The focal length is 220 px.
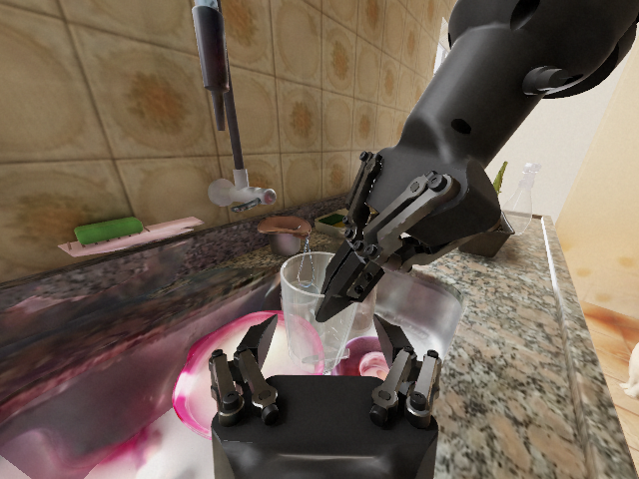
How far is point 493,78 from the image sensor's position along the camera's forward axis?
88 mm

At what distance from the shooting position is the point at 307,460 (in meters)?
0.07

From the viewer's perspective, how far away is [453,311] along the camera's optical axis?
0.39 m

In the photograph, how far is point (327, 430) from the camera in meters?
0.09

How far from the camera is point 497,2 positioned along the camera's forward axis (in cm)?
8.4

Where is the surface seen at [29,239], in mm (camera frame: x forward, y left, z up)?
(291, 361, 1)

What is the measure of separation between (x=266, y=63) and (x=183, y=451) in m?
0.65

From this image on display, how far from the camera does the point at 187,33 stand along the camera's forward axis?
349mm

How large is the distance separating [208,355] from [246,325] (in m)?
0.07

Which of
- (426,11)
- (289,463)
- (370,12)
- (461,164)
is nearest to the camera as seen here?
(289,463)

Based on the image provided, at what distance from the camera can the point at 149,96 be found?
337mm

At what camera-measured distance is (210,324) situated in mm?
375

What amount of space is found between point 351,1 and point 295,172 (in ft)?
1.53

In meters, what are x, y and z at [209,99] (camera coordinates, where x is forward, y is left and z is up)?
(0.394, 0.190, 0.245)

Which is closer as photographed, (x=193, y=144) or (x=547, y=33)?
(x=547, y=33)

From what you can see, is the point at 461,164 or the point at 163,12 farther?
the point at 163,12

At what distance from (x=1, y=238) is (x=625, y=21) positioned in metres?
0.53

